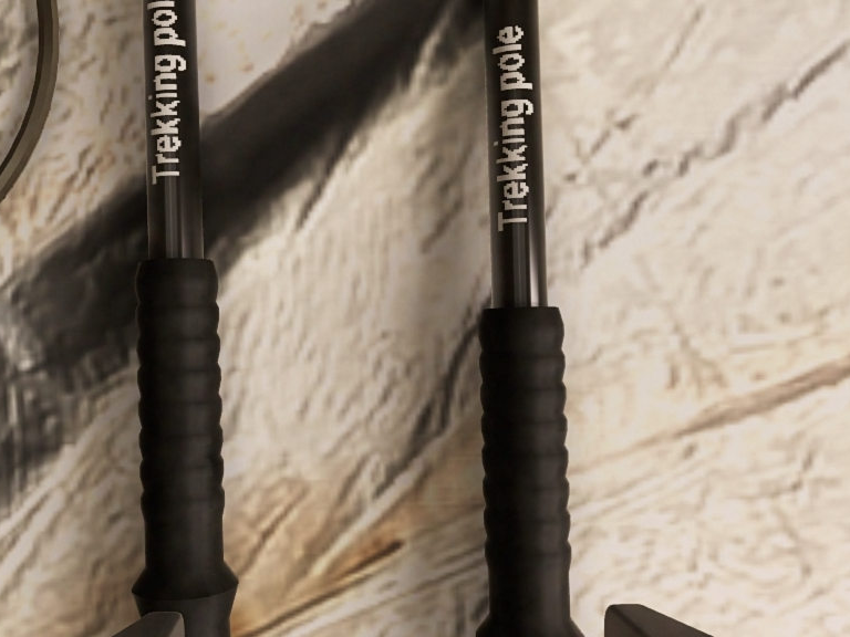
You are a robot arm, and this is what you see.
tool tip to the hose:
200 millimeters
the black trekking pole near x=531, y=473 forward offset from the fingertips along the gripper's pointing direction:
120 millimeters
fingertip move to point x=514, y=19:
right by 44 millimeters, then up by 108 millimeters, then forward by 146 millimeters
required fingertip move to reach point x=170, y=257:
left by 53 millimeters, then up by 41 millimeters, then forward by 136 millimeters
point x=178, y=430 left-right relation to gripper:
left
the black trekking pole near x=531, y=473 side relative to gripper (left/right):
right
